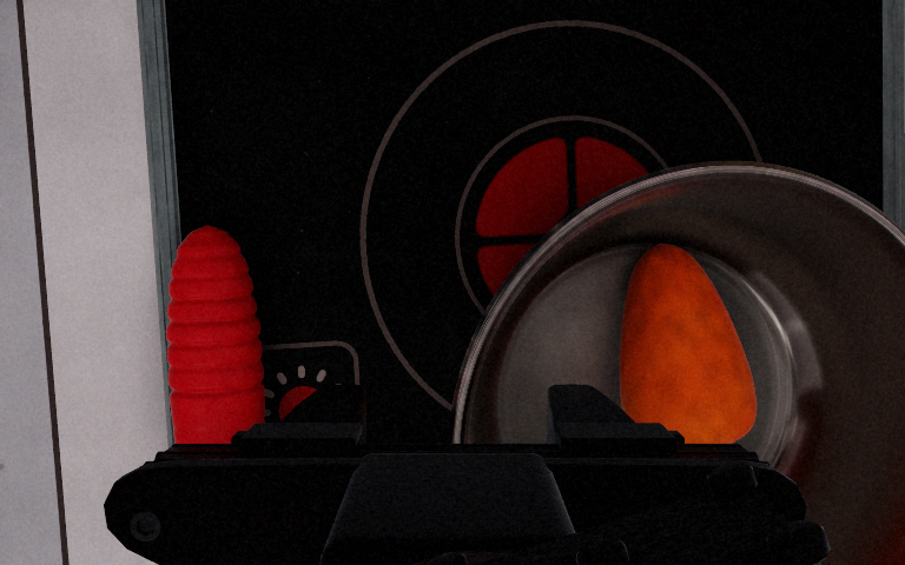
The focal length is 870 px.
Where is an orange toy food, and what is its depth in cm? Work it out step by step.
Position in the image: (688, 391)
Edge pixels: (619, 343), (741, 343)
Size in the image = 741 - 619 = 122 px
Physical size: about 2.8 cm
Depth = focal length * physical size / size in the image = 870 * 2.8 / 122 = 20.0 cm
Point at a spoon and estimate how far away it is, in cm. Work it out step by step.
Position in the image: (209, 277)
Edge pixels: (166, 337), (260, 331)
Size in the image = sqrt((260 - 166)^2 + (337 - 331)^2) = 94 px
Physical size: about 2.1 cm
Depth = focal length * physical size / size in the image = 870 * 2.1 / 94 = 19.4 cm
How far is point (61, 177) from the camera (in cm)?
21.4
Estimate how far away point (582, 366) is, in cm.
22.8
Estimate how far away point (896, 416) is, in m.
0.208
